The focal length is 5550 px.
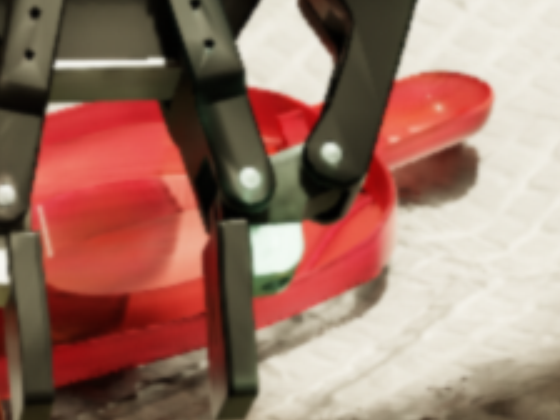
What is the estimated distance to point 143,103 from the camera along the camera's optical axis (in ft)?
4.998

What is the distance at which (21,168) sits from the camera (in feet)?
3.729

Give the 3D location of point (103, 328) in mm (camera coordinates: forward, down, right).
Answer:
(1417, 30, -45)

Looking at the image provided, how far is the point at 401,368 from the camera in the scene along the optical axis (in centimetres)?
140.1

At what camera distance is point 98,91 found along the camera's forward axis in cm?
116.3

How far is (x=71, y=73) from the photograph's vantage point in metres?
1.151

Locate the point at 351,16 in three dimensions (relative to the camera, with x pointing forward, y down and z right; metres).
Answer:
(1.159, -0.040, 0.015)

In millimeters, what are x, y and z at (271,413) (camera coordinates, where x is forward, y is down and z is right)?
(1394, 51, -2)

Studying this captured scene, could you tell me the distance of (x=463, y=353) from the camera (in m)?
1.410

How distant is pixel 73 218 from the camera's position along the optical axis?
1487 mm

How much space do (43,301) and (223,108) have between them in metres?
0.056

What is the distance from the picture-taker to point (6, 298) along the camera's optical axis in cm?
114.2

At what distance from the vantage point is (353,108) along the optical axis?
3.781 feet

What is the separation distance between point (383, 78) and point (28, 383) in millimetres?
101
